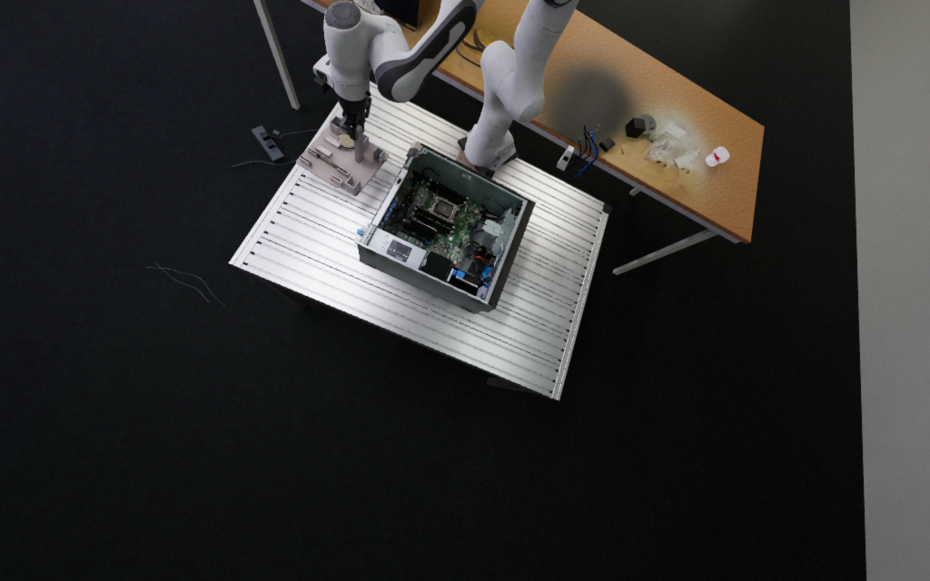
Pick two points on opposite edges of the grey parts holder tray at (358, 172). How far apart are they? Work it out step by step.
Physical size ≈ 22.0 cm
Edges: (318, 136), (370, 179)
Apparent size = √((370 - 318)² + (179 - 136)²) = 67 px
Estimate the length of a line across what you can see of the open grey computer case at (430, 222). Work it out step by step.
Physical size ≈ 45.2 cm
Edges: (384, 199), (513, 263)
Apparent size = √((513 - 384)² + (263 - 199)²) = 144 px
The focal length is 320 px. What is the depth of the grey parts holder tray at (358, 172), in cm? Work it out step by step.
Depth = focal length × physical size / apparent size = 320 × 22.0 / 67 = 105.1 cm
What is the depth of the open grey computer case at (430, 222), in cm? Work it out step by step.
Depth = focal length × physical size / apparent size = 320 × 45.2 / 144 = 100.4 cm
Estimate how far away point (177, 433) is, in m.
1.48
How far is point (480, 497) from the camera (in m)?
1.72
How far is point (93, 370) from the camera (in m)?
1.46
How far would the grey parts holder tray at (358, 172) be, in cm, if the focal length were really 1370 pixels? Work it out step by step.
Depth = focal length × physical size / apparent size = 1370 × 22.0 / 67 = 449.9 cm
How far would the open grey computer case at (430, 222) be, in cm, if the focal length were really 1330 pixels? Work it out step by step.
Depth = focal length × physical size / apparent size = 1330 × 45.2 / 144 = 417.5 cm
